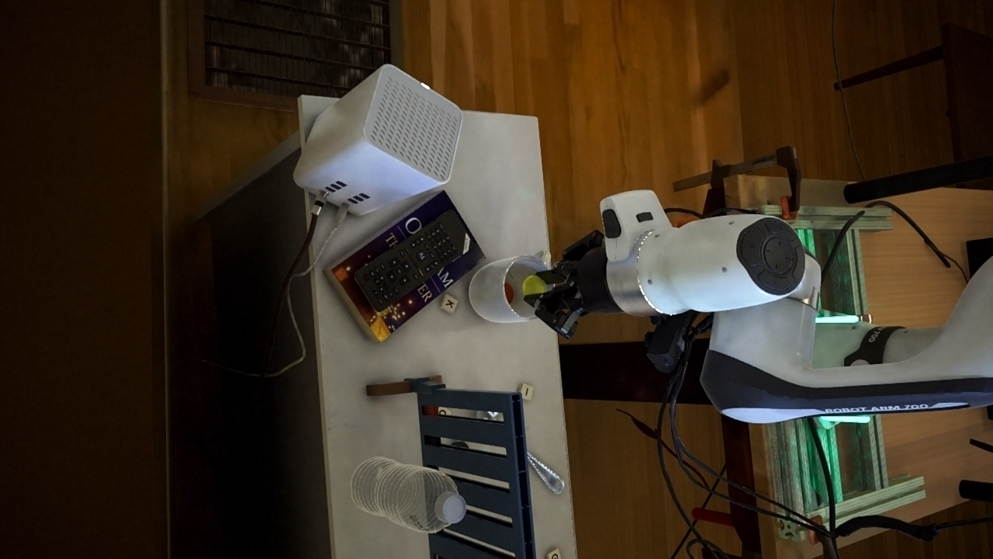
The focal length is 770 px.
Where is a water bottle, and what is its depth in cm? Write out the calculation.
Location: (405, 507)
Edges: (395, 523), (409, 464)
Span in pixels = √((409 − 395)² + (523 − 464)²) = 61 px
Actual span ≈ 6.3 cm
Depth = focal length × actual span ÷ span in pixels = 770 × 6.3 ÷ 61 = 79.5 cm
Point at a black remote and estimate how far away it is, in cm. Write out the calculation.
Location: (395, 265)
Edges: (401, 241), (426, 279)
Span in pixels = √((426 − 401)² + (279 − 241)²) = 45 px
Actual span ≈ 5.5 cm
Depth = focal length × actual span ÷ span in pixels = 770 × 5.5 ÷ 45 = 94.1 cm
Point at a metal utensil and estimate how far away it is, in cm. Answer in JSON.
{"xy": [555, 486], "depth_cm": 107.4}
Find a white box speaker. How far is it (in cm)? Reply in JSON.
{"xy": [352, 147], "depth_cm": 75.7}
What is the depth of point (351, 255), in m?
0.910
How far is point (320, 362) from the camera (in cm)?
91.1
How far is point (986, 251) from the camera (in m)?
1.517
